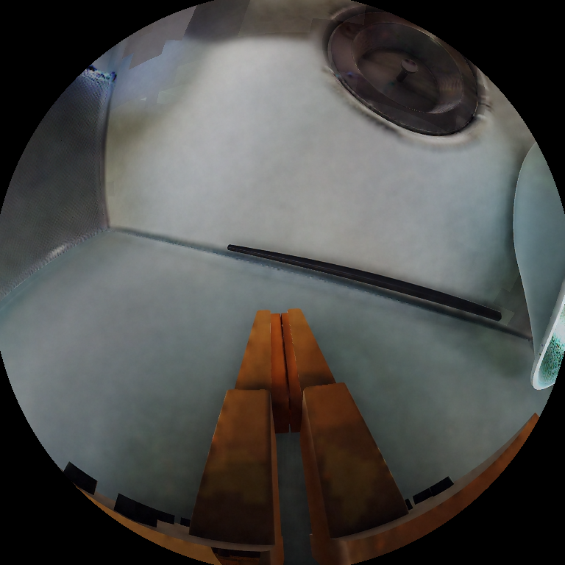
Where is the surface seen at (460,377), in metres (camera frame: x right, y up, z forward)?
(0.105, -0.056, 0.075)

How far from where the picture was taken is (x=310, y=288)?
0.426 ft

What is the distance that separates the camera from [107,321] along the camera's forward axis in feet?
0.25

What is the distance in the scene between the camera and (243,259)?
0.460ft

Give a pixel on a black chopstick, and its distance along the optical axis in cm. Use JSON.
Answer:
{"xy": [379, 280], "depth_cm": 11.6}

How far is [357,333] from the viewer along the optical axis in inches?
3.96

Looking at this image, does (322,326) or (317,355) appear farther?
(322,326)

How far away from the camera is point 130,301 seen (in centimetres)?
9.2

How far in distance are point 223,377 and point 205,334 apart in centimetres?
2.4

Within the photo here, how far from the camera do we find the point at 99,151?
0.368 feet

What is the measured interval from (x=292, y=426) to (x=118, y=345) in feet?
0.28

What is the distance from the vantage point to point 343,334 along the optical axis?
0.325 feet

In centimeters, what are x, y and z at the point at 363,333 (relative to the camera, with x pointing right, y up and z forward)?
(4.5, -2.8, 10.1)

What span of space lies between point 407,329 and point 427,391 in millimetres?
45

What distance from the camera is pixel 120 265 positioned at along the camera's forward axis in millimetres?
119

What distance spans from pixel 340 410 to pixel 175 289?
11.2cm

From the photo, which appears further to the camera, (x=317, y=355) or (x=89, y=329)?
(x=89, y=329)

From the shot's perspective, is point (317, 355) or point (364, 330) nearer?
point (317, 355)
